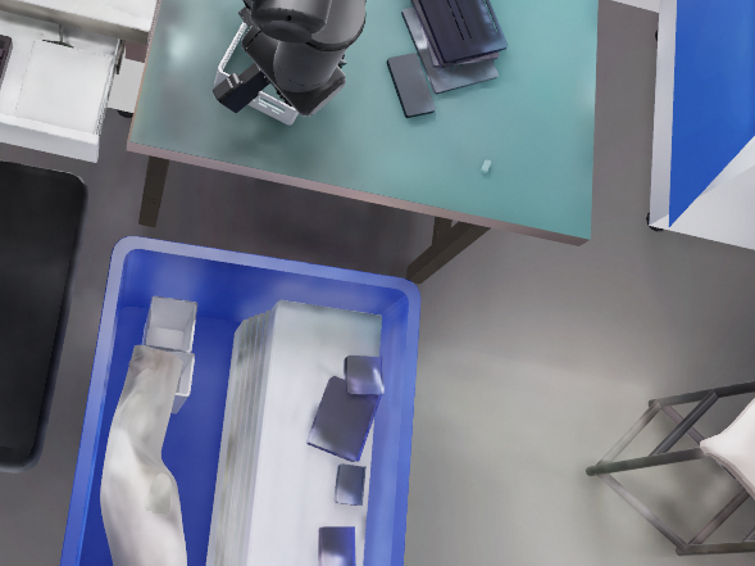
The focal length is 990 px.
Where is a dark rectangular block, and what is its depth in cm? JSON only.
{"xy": [331, 433], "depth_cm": 158.0}
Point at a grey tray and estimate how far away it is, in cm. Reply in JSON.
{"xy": [480, 72], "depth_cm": 164.6}
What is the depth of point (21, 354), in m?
1.869
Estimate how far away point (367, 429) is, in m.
1.593
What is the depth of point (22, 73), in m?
1.579
